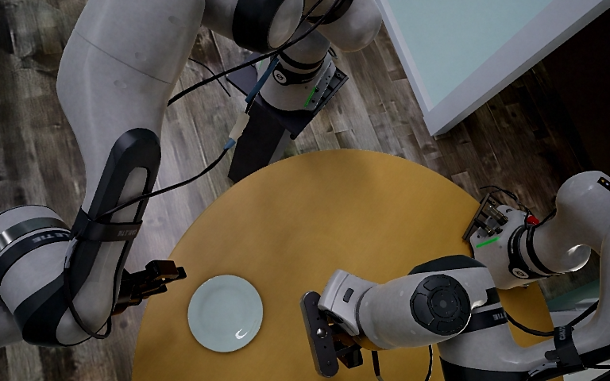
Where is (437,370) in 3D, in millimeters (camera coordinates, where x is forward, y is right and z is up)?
(998, 305, -415)

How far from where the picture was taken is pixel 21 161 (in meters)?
1.629

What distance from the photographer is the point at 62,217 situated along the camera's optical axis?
1.605 meters

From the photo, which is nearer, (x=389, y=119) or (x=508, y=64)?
(x=508, y=64)

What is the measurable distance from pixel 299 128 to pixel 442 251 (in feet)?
1.559

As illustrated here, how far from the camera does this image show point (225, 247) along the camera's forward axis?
96.1 cm

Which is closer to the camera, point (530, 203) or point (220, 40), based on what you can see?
point (220, 40)

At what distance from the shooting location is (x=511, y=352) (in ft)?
1.729

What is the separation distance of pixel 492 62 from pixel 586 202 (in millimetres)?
1095

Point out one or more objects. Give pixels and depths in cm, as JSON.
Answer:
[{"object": "white plate", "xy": [240, 309], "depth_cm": 92.5}]

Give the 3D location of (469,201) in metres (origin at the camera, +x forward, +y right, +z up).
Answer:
(1.165, 0.442, -0.029)

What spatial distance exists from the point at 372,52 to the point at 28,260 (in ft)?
6.677

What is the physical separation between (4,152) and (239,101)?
93.0cm

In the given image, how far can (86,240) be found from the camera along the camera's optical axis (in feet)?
1.399

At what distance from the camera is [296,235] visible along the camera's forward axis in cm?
101.2

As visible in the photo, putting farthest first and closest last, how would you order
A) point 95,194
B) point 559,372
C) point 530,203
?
point 530,203, point 559,372, point 95,194

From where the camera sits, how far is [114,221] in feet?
1.440

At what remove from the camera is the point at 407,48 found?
2.219 metres
